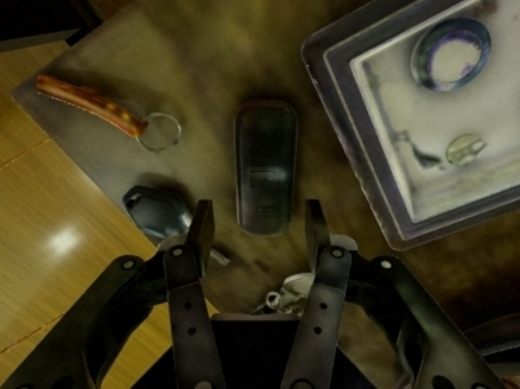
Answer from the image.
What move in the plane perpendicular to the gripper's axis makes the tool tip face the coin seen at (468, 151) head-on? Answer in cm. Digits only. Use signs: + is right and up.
12.3, 2.6
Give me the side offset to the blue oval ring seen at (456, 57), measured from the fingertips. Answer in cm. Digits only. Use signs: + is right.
9.6
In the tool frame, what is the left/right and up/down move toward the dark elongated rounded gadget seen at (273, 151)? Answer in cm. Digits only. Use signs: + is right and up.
0.8, 2.9
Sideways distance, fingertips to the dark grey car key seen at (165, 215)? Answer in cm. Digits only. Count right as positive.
-6.1
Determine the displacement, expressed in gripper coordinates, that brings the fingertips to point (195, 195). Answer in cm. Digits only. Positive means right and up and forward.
-4.4, -1.1, 3.0
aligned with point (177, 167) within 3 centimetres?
no
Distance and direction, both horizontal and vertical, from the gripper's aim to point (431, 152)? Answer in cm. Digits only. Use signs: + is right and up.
10.3, 2.4
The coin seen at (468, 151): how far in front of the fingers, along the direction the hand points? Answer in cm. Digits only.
2.2
